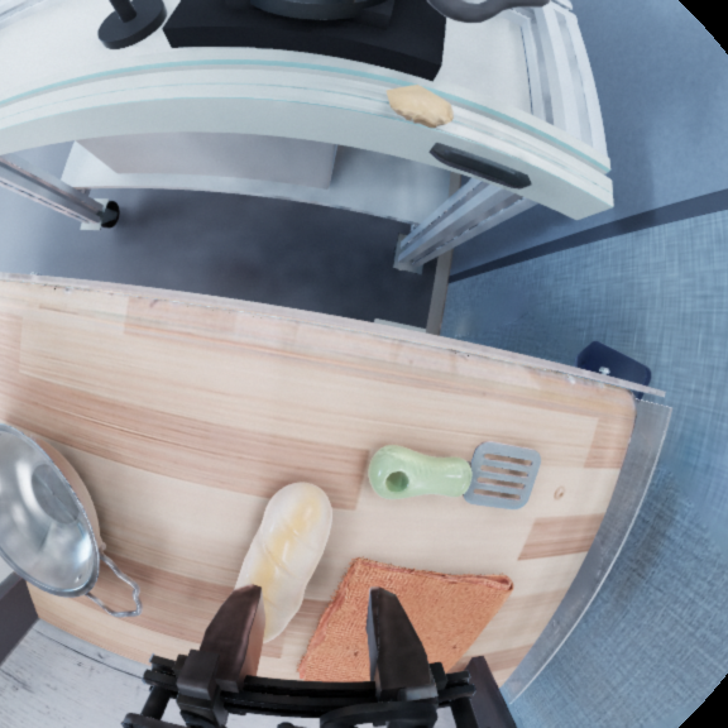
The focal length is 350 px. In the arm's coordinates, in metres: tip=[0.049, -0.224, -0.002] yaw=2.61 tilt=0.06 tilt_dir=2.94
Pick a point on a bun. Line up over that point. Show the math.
Bun: at (286, 518)
Going straight down, the gripper lands at: (311, 575)
Offset right in the picture ≈ -0.008 m
Offset up in the picture ≈ 0.032 m
Picture right, in the arm's axes = (cos(yaw), sin(yaw)) = (cos(2.61), sin(2.61)) = (-0.862, 0.507)
Picture up, in the arm's axes = (-sin(yaw), cos(yaw)) = (-0.507, -0.862)
Move = offset right * picture right + offset up * picture up = -0.008 * (-0.862, 0.507) + 0.032 * (-0.507, -0.862) = (-0.009, -0.032) m
New position = tip + move = (0.049, -0.224) + (-0.009, -0.032) = (0.040, -0.256) m
Distance to move = sqrt((-0.009)^2 + (-0.032)^2) = 0.033 m
Lined up already (within 0.02 m)? 0.033 >= 0.02, so no
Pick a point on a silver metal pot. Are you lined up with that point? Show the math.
Silver metal pot: at (67, 552)
Going straight down, the gripper lands at: (311, 575)
Offset right in the picture ≈ -0.138 m
Offset up in the picture ≈ -0.015 m (measured parallel to the ground, though from here the point appears above the landing spot)
Picture right, in the arm's axes = (cos(yaw), sin(yaw)) = (cos(2.61), sin(2.61)) = (-0.862, 0.507)
Picture up, in the arm's axes = (-sin(yaw), cos(yaw)) = (-0.507, -0.862)
Move = offset right * picture right + offset up * picture up = -0.138 * (-0.862, 0.507) + (-0.015) * (-0.507, -0.862) = (0.127, -0.057) m
New position = tip + move = (0.049, -0.224) + (0.127, -0.057) = (0.176, -0.281) m
Distance to move = sqrt(0.127^2 + (-0.057)^2) = 0.139 m
Lined up (within 0.02 m)? 0.139 >= 0.02, so no
